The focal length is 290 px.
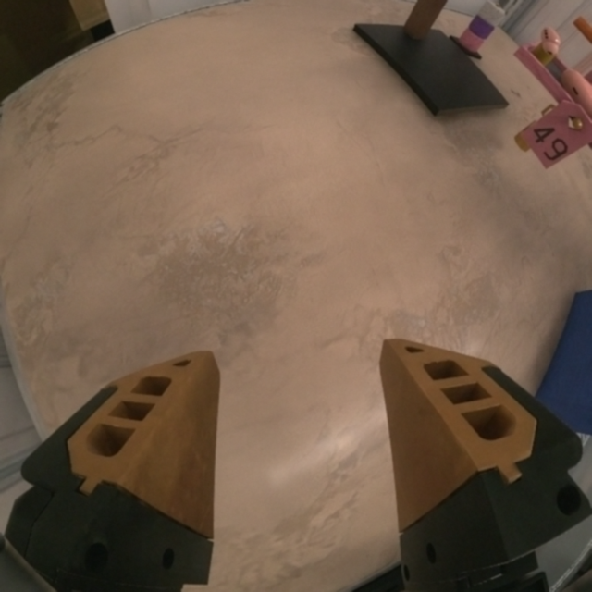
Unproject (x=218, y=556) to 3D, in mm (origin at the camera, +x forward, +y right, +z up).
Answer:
(173, -66, -223)

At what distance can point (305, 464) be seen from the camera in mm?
198

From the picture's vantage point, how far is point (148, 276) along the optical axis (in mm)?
202

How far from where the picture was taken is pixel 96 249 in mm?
198

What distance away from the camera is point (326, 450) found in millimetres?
202

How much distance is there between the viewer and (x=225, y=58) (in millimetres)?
244

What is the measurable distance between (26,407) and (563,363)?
0.610 m

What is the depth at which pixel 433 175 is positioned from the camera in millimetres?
255

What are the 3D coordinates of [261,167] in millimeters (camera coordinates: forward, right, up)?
(228, -29, 108)

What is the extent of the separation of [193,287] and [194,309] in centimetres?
1.6

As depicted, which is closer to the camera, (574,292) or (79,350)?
(79,350)

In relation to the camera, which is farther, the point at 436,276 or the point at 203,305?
the point at 436,276

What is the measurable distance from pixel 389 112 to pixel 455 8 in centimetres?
67.1

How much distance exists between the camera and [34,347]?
17.6 centimetres

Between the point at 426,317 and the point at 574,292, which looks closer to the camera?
the point at 426,317

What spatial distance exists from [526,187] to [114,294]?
1.570 feet

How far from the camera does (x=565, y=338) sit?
0.249m

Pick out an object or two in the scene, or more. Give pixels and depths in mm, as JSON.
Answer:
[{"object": "purple cylinder", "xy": [474, 27], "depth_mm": 268}, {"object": "stand", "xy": [403, 46], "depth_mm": 272}, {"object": "pink tag", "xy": [558, 134], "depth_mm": 132}]
